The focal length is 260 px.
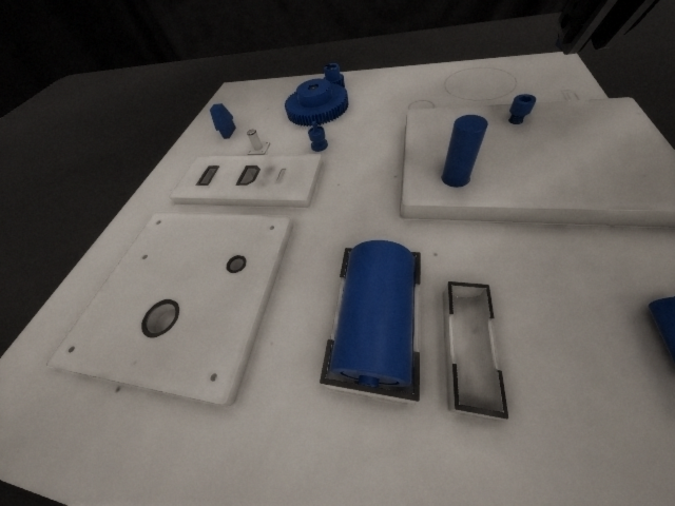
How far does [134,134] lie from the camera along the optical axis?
306mm

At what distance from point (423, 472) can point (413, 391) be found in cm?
3.3

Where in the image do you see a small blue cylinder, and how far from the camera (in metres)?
(319, 134), 0.209 metres

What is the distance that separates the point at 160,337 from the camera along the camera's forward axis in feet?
0.452

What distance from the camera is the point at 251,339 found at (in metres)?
0.133

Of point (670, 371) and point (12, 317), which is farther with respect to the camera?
point (12, 317)

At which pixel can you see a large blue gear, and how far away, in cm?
[313, 103], 24.1 cm

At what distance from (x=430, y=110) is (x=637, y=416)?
0.211 meters

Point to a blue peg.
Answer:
(459, 152)

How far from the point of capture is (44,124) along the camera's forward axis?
364 mm

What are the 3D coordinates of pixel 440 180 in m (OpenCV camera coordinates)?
(0.065, -0.046, 0.163)

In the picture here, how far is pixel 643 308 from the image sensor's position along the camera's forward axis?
0.119 metres

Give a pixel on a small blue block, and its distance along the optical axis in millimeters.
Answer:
(217,114), 238 millimeters

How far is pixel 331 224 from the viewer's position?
0.574 ft

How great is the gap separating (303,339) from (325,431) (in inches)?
1.63

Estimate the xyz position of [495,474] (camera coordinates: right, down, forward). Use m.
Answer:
(0.059, 0.083, 0.096)

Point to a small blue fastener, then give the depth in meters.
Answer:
(519, 104), 0.170 meters

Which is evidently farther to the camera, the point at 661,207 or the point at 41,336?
the point at 41,336

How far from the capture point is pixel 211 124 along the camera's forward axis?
0.276m

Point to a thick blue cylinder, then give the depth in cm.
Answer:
(387, 358), 9.4 cm

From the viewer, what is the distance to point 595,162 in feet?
0.498

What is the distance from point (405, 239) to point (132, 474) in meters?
0.175

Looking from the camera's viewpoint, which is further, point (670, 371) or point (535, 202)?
point (535, 202)
